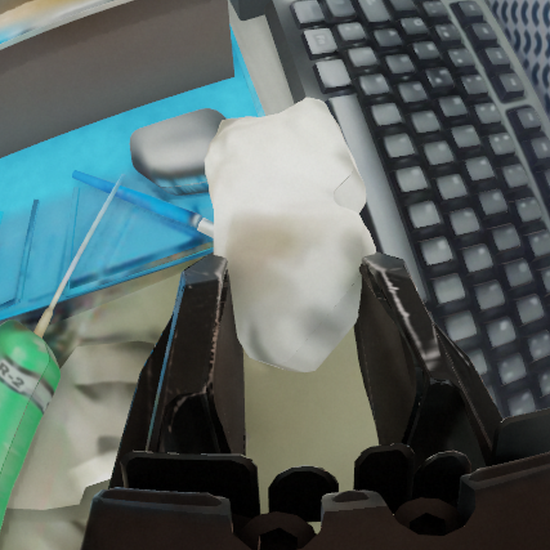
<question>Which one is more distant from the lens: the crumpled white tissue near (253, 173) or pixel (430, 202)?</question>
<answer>pixel (430, 202)</answer>
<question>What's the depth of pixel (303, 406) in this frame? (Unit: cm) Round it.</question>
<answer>22 centimetres</answer>
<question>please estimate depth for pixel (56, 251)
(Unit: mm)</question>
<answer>233 millimetres</answer>
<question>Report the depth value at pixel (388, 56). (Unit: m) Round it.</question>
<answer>0.24 metres</answer>
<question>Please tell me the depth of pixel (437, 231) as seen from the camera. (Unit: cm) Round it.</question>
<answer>22 centimetres</answer>
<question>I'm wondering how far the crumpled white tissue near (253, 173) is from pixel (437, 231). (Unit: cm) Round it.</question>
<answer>16 centimetres</answer>
